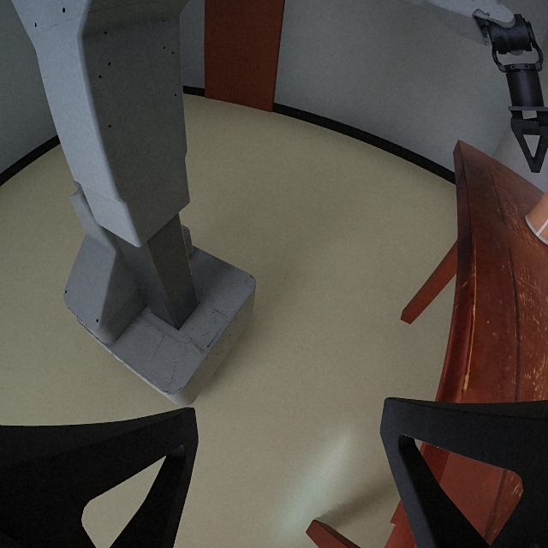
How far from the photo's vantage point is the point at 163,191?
1.608 feet

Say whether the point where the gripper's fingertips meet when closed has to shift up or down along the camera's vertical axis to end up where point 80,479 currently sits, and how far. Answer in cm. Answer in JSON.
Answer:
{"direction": "up", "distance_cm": 1.9}

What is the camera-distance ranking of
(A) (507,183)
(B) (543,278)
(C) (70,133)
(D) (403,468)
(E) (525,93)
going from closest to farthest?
(D) (403,468), (E) (525,93), (C) (70,133), (B) (543,278), (A) (507,183)

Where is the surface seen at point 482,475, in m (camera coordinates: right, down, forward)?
(0.207, 0.200, 0.176)

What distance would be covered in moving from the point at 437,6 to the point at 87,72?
0.52 meters

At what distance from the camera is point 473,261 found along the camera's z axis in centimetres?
35.3

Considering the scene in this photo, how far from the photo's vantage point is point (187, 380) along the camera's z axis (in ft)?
2.46

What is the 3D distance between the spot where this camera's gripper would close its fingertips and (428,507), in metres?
0.05

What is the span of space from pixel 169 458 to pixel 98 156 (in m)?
0.41

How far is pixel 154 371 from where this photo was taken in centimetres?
75.4

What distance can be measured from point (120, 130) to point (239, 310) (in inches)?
26.49

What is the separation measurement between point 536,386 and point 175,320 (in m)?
0.85

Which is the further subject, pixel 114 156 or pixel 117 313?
pixel 117 313

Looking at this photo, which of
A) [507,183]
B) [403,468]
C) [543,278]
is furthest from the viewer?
[507,183]

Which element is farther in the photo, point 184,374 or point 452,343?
point 184,374

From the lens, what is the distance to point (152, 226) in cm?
50.9

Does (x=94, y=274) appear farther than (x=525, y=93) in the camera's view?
Yes

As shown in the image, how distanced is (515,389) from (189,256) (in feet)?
3.30

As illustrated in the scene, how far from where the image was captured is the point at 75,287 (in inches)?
28.79

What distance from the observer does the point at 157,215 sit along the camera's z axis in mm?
506

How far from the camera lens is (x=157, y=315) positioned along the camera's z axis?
2.812 ft

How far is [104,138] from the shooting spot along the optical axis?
12.35 inches

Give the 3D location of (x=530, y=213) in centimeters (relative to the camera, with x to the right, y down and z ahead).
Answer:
(57.9, -13.6, 44.5)

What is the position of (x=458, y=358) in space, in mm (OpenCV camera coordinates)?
(219, 100, 278)

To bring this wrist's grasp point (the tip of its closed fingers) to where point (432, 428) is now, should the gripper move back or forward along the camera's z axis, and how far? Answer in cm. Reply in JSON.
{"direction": "back", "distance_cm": 3.1}

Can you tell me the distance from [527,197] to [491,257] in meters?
0.44

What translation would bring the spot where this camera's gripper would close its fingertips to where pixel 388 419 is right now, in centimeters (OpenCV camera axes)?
(3.1, -0.3, -0.6)
